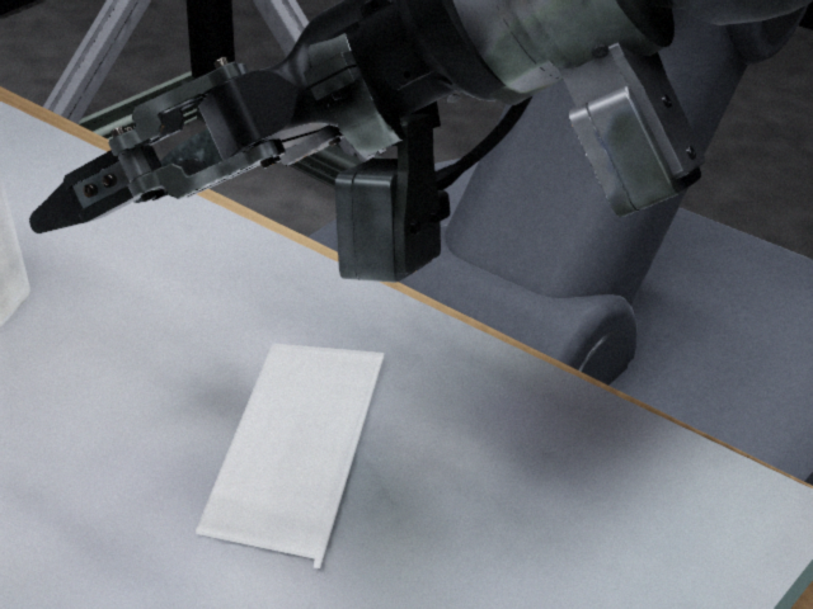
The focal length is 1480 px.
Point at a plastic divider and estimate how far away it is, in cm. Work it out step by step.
Position in the image: (302, 391)
Edge pixels: (237, 427), (351, 462)
Apparent size = sqrt((351 - 237)^2 + (462 - 427)^2) = 119 px
True size ≈ 5.4 cm
Distance from the camera = focal length * true size / apparent size = 1480 * 5.4 / 119 = 67.2 cm
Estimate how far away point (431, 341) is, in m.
0.709
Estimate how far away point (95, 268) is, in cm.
75.3
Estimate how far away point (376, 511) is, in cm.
61.3
